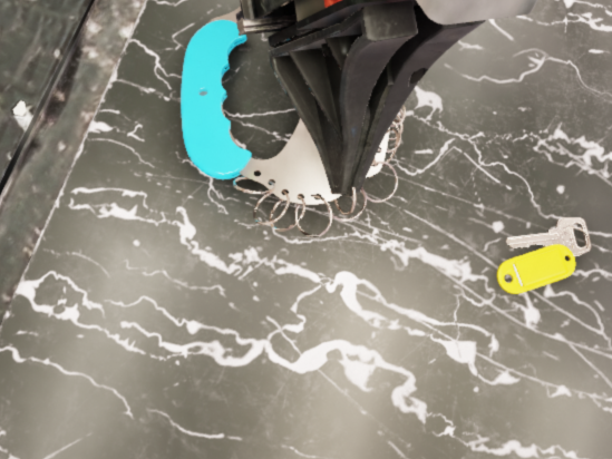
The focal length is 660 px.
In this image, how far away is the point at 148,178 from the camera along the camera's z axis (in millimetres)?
399

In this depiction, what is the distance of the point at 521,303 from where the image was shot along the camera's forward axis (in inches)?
15.67

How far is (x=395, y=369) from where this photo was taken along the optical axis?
38.2 cm

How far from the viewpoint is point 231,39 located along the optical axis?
40.6 centimetres

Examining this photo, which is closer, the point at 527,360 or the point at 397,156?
the point at 527,360

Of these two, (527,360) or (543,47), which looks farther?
(543,47)

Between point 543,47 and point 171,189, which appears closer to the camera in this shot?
point 171,189

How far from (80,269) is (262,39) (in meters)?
0.18

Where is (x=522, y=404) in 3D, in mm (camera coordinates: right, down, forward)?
(125, 101, 383)

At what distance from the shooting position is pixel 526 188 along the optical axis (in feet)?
1.37

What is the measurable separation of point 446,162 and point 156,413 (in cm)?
22.9

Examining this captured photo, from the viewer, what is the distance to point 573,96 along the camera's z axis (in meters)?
0.43

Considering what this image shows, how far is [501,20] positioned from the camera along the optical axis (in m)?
0.45

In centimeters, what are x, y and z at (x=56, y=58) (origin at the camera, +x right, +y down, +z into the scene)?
(-15.7, -10.7, 41.5)

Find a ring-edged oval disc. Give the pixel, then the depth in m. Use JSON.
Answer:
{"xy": [201, 104], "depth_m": 0.381}

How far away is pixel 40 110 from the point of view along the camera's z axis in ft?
1.37

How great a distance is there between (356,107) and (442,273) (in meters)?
0.14

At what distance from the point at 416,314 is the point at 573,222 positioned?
116mm
